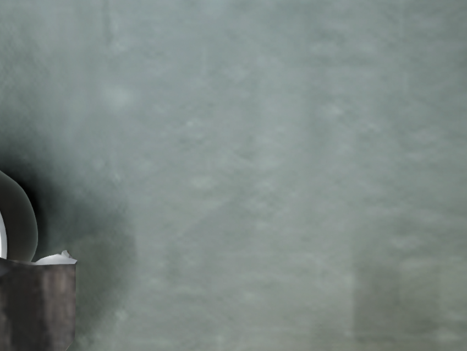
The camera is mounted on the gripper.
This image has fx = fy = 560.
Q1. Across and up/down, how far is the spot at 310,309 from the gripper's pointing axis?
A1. It's 0.009 m right and 0.041 m down.

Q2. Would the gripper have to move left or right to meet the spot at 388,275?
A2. It's right for the spot at 388,275.

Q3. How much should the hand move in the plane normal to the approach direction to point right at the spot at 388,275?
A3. Move 0.030 m right and 0.029 m down.

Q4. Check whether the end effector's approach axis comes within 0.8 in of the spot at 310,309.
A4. no

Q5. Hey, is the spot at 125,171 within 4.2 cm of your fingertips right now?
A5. no

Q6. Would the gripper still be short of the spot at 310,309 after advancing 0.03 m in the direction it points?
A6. yes

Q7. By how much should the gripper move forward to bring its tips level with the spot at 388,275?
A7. 0.058 m more.

